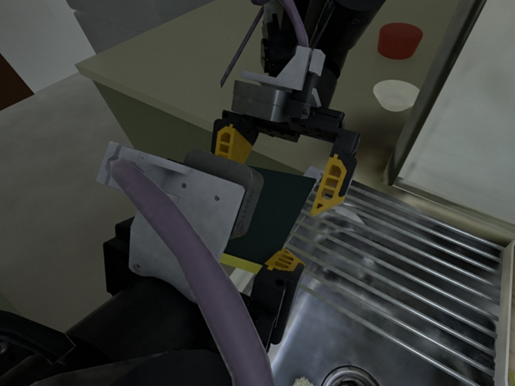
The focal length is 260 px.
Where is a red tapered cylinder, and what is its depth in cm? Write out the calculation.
Location: (399, 46)
Endpoints: (378, 38), (419, 43)
Span in the image = √((419 − 378)² + (43 − 38)²) = 41 px
Physical span ≈ 10.1 cm
Depth = focal length × physical span / span in the image = 260 × 10.1 / 41 = 64.0 cm
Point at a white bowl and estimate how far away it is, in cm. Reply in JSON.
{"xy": [398, 95], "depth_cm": 57.4}
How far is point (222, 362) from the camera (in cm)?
6.7
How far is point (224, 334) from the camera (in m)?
0.048
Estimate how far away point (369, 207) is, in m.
0.406
